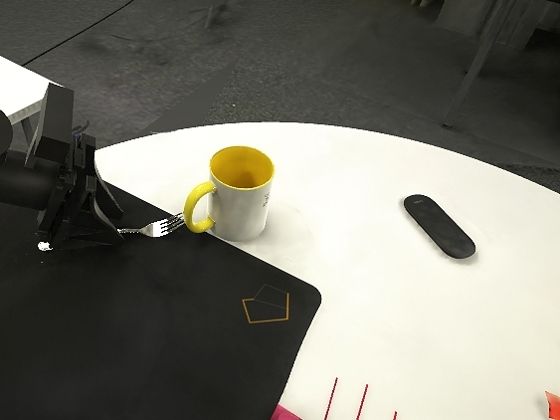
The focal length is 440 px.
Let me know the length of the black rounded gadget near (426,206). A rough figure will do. about 12 cm
